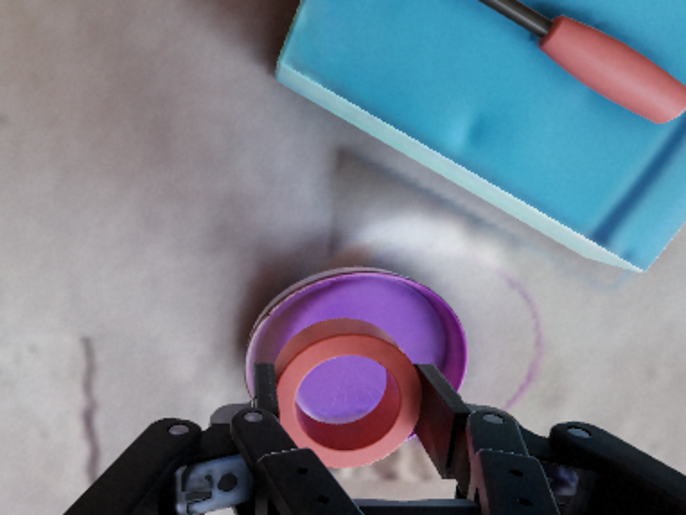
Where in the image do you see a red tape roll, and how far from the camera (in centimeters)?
(367, 340), 15.3 centimeters

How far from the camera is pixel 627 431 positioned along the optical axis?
262 millimetres

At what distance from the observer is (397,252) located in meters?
0.224

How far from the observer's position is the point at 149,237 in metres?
0.202

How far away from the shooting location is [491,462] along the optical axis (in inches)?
3.98

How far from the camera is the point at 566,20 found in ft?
0.567

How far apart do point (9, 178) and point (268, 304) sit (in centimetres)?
12.0

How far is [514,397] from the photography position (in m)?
0.248

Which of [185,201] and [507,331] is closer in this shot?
[185,201]

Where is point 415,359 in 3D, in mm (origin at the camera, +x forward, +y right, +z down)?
(233, 31, 50)

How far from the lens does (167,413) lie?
217 millimetres

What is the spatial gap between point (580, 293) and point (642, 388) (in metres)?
0.062

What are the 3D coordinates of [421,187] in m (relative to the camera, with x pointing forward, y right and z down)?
(0.221, 0.029, -0.026)

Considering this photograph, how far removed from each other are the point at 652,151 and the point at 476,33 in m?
0.075

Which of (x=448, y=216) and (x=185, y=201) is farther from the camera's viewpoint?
(x=448, y=216)

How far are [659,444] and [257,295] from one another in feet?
0.714

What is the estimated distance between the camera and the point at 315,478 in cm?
8.9
